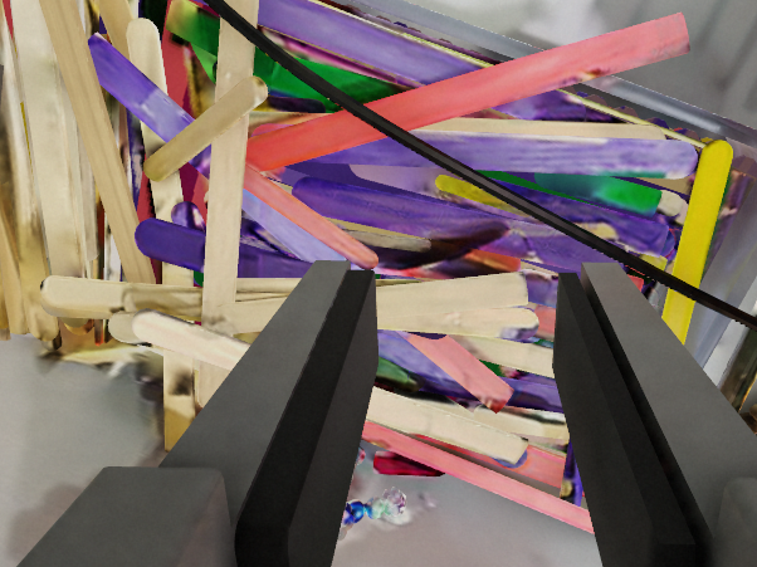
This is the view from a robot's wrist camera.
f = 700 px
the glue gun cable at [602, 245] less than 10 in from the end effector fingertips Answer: yes
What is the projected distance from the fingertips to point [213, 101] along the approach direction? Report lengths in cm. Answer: 15.9 cm forward.
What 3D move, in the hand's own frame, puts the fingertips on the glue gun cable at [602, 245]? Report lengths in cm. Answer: The fingertips will meet the glue gun cable at [602, 245] after a gripper-frame move of 4.0 cm to the right, 2.7 cm down and 11.3 cm forward.
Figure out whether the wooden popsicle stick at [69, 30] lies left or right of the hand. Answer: Easy: left.
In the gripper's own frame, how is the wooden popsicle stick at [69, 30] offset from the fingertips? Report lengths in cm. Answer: The gripper should go 10.6 cm to the left, 2.8 cm up and 12.4 cm forward.
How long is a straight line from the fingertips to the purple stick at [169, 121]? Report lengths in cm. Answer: Around 15.1 cm, I'd say.
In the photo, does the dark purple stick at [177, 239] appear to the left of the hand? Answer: yes
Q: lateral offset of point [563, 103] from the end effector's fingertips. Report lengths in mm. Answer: 27 mm to the right or so.
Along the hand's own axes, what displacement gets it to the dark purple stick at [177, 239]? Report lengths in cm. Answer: In the tool frame, the offset from the fingertips to the dark purple stick at [177, 239] is 8.6 cm to the left, 3.0 cm down and 12.6 cm forward.
